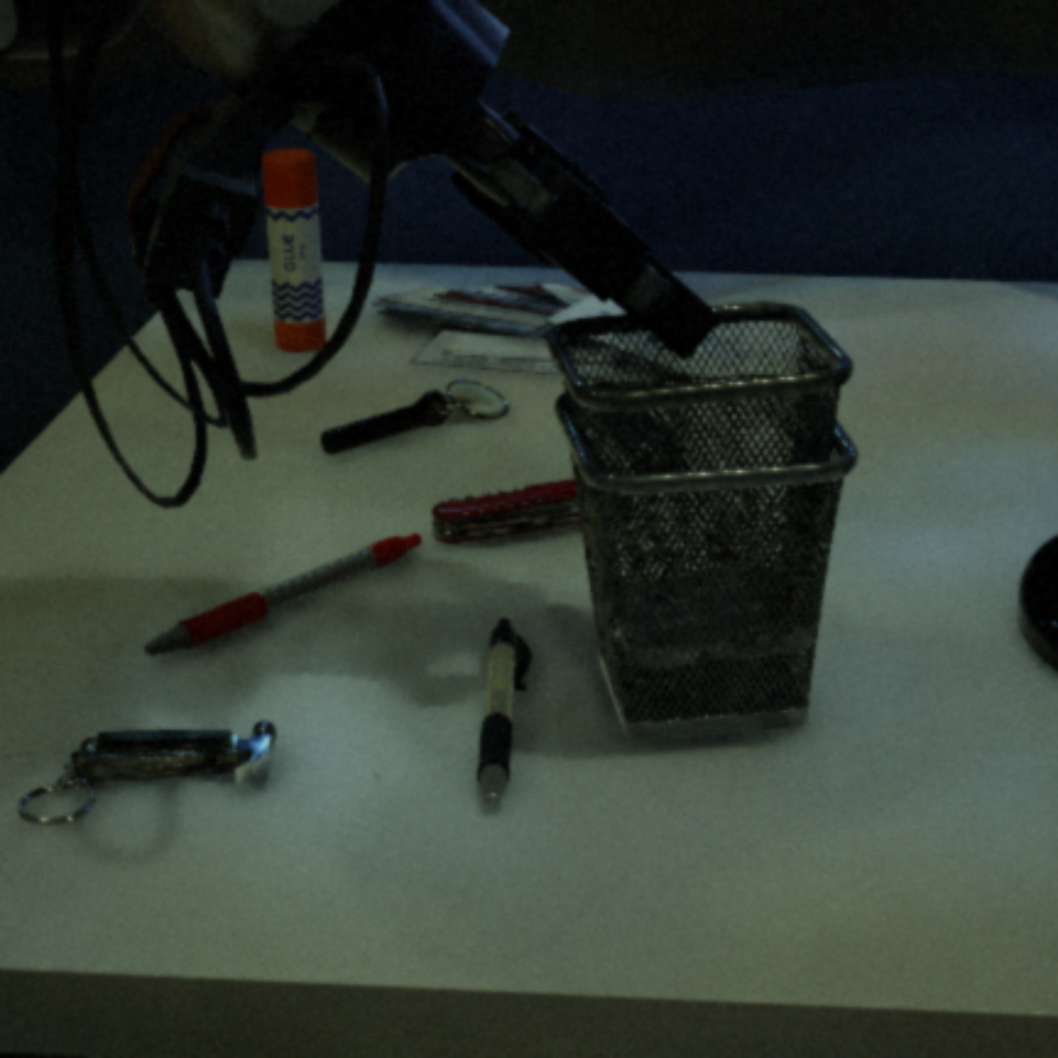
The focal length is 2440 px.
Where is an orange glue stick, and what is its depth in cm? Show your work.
Position in the image: (300, 287)
Edge pixels: (291, 208), (302, 352)
Size in pixels = √((302 - 291)² + (352 - 208)²) = 144 px
Actual size ≈ 7.7 cm
Distance = focal length × actual size / size in pixels = 2440 × 7.7 / 144 = 130.5 cm
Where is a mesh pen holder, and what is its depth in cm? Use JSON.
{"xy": [640, 711], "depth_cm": 90.4}
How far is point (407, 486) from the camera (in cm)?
111.4
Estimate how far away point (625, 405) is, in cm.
81.8
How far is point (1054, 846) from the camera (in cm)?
82.3
